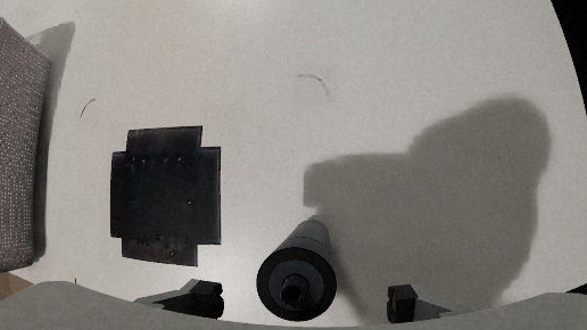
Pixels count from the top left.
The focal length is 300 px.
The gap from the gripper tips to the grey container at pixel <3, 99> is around 44.6 cm.
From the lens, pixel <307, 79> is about 32.1 cm away.
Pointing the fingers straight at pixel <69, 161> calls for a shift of 32.7 cm to the left and 5.0 cm up.
